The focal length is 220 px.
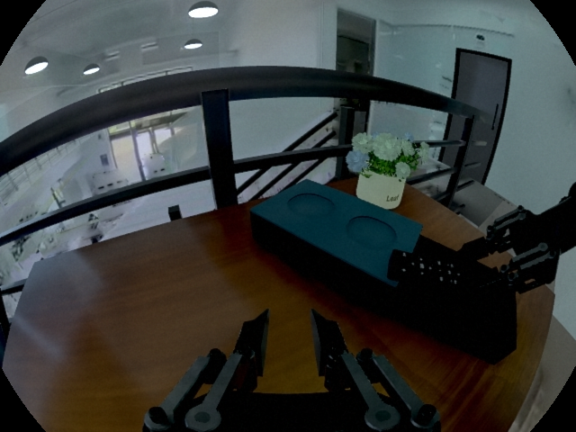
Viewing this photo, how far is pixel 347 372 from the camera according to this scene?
66 millimetres

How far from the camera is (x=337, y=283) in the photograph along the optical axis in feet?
0.931

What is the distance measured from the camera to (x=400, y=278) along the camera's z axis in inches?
7.63

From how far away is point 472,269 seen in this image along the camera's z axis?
186 millimetres

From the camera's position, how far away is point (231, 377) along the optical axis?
62 mm

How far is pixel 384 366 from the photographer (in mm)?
65

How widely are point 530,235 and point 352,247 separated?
0.215 meters

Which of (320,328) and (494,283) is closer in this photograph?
(320,328)

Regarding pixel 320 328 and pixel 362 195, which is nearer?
pixel 320 328

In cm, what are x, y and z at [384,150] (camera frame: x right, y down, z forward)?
(17.2, -11.6, 36.1)

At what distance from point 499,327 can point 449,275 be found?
17.0cm

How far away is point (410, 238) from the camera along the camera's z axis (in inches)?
11.20

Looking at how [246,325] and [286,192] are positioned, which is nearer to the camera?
[246,325]

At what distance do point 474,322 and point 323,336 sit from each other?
0.283 m

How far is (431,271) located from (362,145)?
27.9 centimetres

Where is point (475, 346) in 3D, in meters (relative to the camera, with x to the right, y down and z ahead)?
(0.228, 0.158, 0.170)

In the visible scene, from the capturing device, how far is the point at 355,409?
5.1 centimetres
